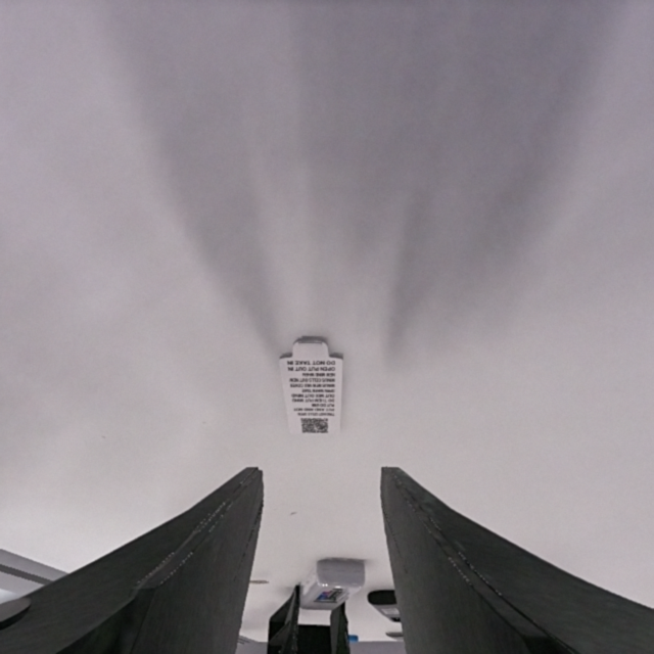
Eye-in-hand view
d(the white remote control at x=325, y=568, point x=74, y=109):
0.36 m
3D dist point x=64, y=147 to the white remote battery cover at x=321, y=382:
0.10 m
farther from camera (the white remote battery cover at x=321, y=382 vs the white remote control at x=325, y=568):
the white remote control
point x=64, y=147 camera depth:
0.08 m
d(point x=540, y=480, point x=146, y=56):
0.25 m
